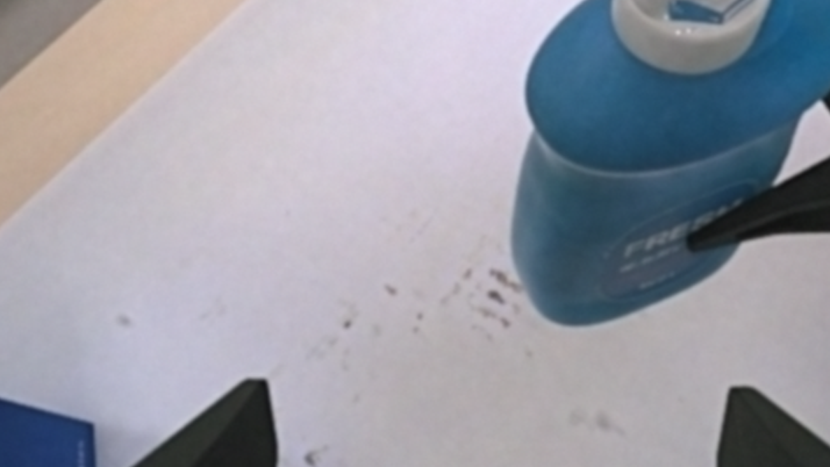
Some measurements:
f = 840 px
Q1. In order to align with the blue plastic bottle near (718, 143), should the arm translate left or right?
A1. The blue plastic bottle near (718, 143)? right.

Q2. How far left or right should I steer the arm to line up with pixel (690, 201) in meters?
A2. Just about 0.059 meters to the right.

Q3. How far forward, along the gripper's axis, is the blue plastic bottle near (718, 143) from the tips of the jaws in meters?
A3. That'd be 0.105 meters.

Q4. Range to pixel (690, 201) in meters?
A4. Approximately 0.246 meters.

